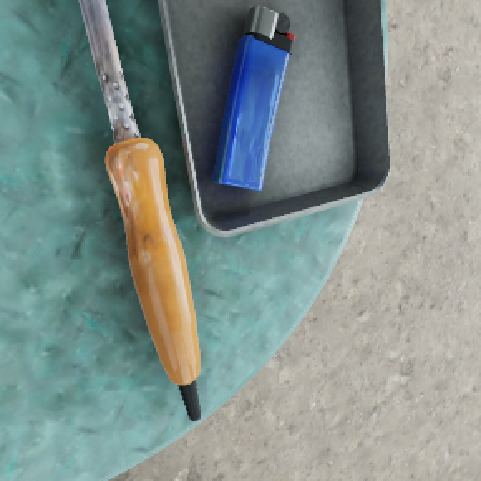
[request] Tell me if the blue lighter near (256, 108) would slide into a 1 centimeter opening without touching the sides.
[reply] No
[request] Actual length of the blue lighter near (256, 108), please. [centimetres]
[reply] 7.9
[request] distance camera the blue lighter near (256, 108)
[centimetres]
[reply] 17.2
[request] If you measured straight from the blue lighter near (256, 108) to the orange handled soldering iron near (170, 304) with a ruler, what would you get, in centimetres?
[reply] 9.6
